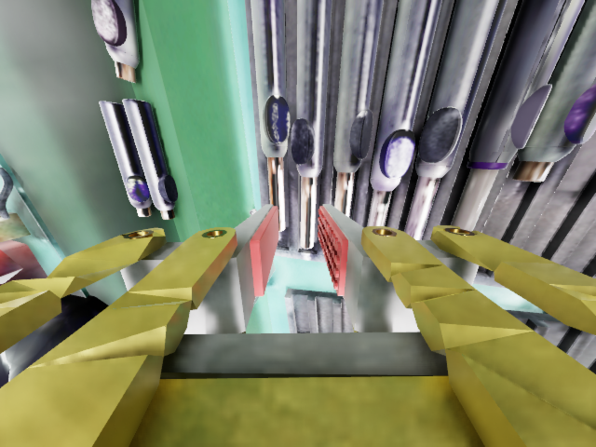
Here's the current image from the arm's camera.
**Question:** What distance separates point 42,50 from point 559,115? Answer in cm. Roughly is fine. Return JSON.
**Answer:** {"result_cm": 54}

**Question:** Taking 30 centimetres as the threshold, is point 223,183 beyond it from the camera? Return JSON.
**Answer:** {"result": false}

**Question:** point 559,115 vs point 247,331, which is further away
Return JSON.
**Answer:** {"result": "point 247,331"}

